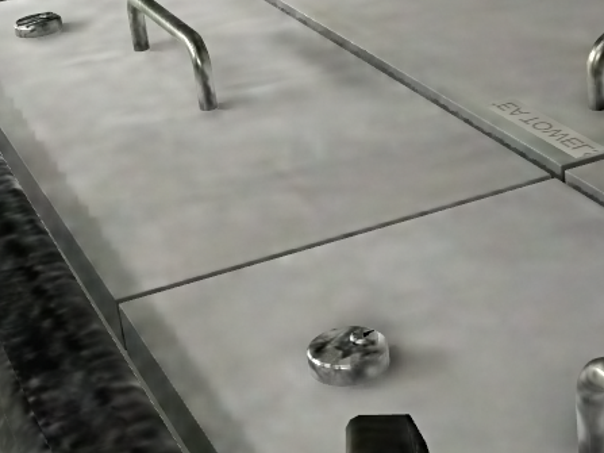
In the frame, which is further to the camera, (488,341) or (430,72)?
(430,72)

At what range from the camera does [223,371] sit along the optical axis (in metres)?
0.42

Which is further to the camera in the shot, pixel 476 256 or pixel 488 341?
pixel 476 256

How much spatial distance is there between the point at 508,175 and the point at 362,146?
65 millimetres

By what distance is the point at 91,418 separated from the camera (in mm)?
383

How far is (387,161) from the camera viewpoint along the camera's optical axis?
0.54 meters

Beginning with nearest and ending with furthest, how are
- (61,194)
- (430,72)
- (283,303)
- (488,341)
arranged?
(488,341) → (283,303) → (61,194) → (430,72)

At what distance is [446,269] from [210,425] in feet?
0.34

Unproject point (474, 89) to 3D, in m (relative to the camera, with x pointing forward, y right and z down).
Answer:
(0.590, 0.070, -0.055)

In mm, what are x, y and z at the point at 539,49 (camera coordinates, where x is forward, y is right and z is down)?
(625, 101, -76)

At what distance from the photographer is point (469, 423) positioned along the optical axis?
0.38 metres

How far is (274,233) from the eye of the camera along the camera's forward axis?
495 millimetres

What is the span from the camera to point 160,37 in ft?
2.35

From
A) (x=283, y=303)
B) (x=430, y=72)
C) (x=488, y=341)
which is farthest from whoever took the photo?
(x=430, y=72)

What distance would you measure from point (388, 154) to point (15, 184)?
0.454ft

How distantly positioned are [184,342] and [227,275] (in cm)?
4.3

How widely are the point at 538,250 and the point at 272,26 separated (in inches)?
11.22

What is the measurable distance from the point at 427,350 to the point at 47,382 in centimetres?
10.6

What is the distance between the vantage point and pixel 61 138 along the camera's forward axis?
23.78 inches

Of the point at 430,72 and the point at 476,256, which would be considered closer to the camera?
the point at 476,256

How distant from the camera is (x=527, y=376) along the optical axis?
395 millimetres

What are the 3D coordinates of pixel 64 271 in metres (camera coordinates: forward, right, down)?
(0.465, -0.076, 0.014)

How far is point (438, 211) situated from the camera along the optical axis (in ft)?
1.63
